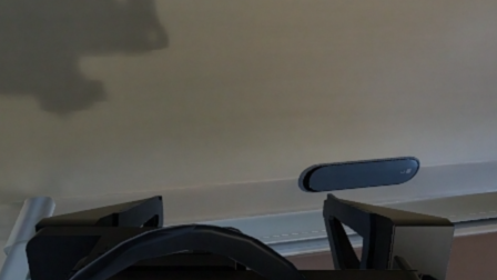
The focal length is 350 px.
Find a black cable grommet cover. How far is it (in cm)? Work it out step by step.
Pixel: (345, 171)
Edge pixels: (308, 179), (417, 169)
Size in pixels = sqrt((417 - 308)**2 + (179 - 169)**2) = 109 px
Actual size ~ 19.2 cm
Depth = focal length * actual size / size in pixels = 350 * 19.2 / 109 = 61.7 cm
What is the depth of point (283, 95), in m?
0.469
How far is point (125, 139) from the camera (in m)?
0.472
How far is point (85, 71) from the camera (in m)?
0.407
